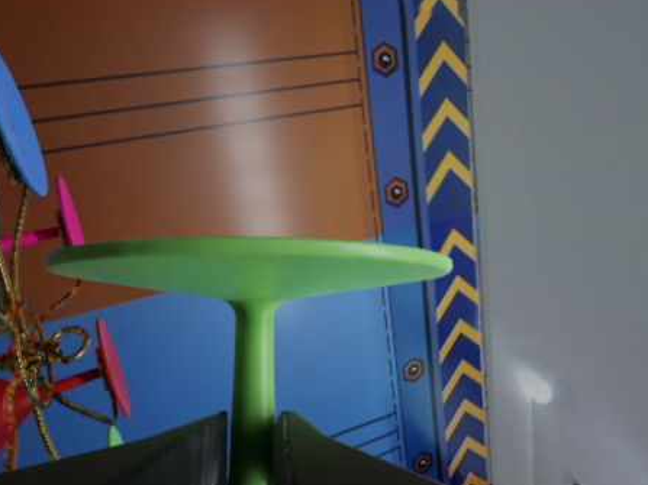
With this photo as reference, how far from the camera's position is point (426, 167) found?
0.751 meters

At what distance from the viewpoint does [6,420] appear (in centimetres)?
15.9

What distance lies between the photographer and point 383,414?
0.802m

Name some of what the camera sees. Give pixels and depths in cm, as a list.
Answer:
- light green wine glass [232, 274]: 6.4 cm
- wine glass rack [42, 355]: 22.3 cm

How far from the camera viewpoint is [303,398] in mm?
727

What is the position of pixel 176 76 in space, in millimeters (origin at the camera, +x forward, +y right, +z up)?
(564, -186, 210)

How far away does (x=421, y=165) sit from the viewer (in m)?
0.746

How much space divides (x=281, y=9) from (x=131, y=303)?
0.440 meters

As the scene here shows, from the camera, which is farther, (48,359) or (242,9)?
(242,9)

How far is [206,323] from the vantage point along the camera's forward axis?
0.637 m

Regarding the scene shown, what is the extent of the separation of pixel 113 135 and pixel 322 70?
29.8 cm

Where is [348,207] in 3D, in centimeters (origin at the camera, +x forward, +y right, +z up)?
(70.3, 3.7, 5.4)

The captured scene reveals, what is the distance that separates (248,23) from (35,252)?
1.293 ft

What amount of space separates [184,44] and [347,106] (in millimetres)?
241

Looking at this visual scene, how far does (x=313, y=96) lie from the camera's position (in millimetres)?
649

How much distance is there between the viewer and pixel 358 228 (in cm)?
71.7

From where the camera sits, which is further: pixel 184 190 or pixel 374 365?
pixel 374 365

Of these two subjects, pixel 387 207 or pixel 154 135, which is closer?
pixel 154 135
